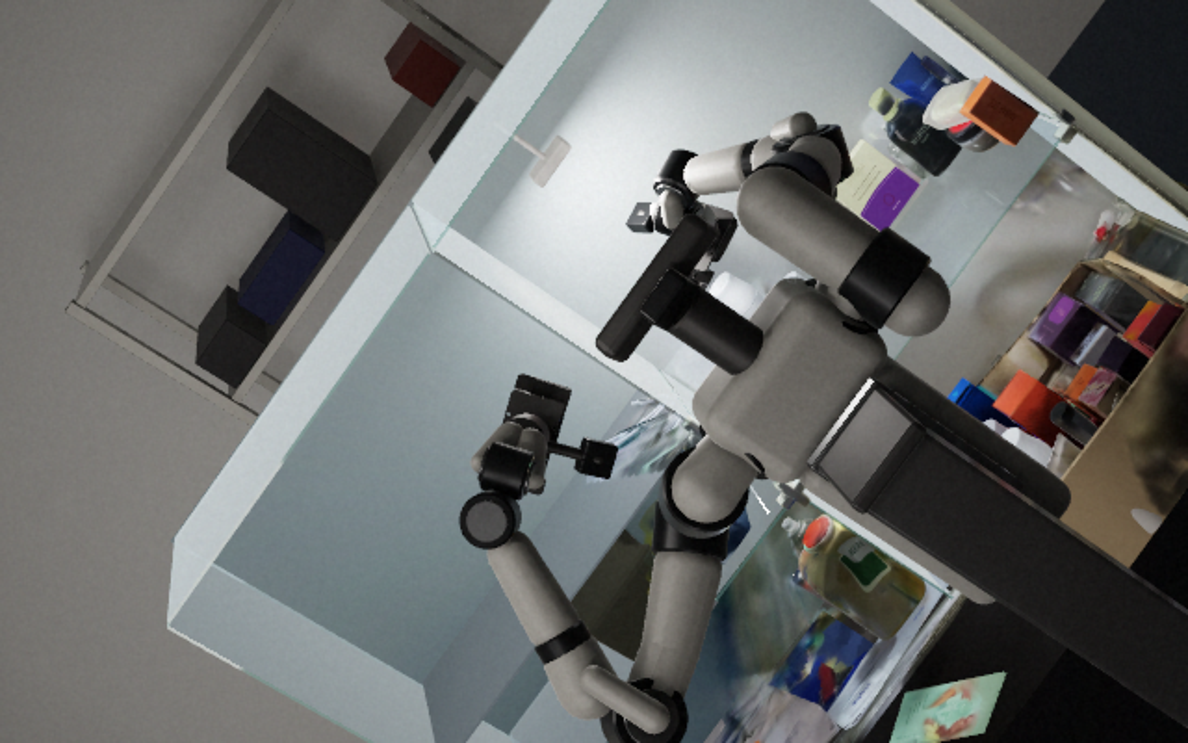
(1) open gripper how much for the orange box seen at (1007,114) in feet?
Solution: 0.2 ft
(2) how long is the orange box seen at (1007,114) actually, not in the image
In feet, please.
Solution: 0.3 ft
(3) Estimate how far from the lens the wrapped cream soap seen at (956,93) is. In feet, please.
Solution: 8.7 ft
